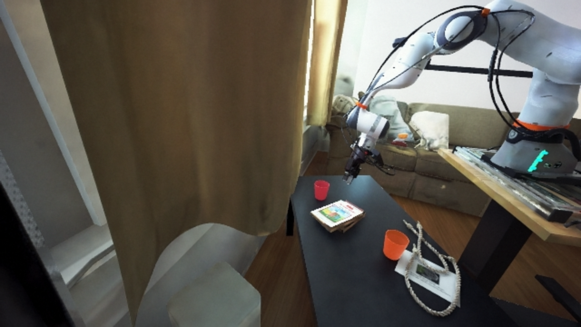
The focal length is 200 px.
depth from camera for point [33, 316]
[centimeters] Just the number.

9.7

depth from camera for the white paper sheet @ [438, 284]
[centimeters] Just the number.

64.5

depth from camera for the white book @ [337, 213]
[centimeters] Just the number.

89.6

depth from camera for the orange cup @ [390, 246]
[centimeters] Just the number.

70.2

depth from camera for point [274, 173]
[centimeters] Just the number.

38.6

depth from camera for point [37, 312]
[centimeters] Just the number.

10.5

